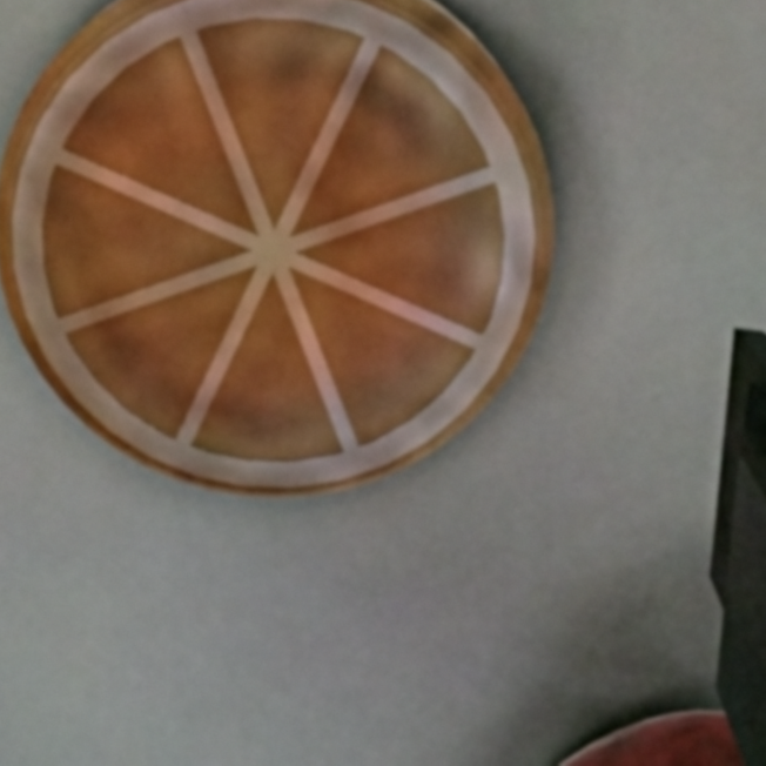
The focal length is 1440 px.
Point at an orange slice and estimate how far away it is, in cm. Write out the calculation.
Position in the image: (190, 168)
Edges: (101, 10), (446, 441)
Size in the image = √((446 - 101)² + (441 - 10)²) = 552 px
True size ≈ 5.5 cm
Depth = focal length × true size / size in the image = 1440 × 5.5 / 552 = 14.3 cm
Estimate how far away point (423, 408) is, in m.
0.147
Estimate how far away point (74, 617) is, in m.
0.178
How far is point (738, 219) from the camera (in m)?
0.162
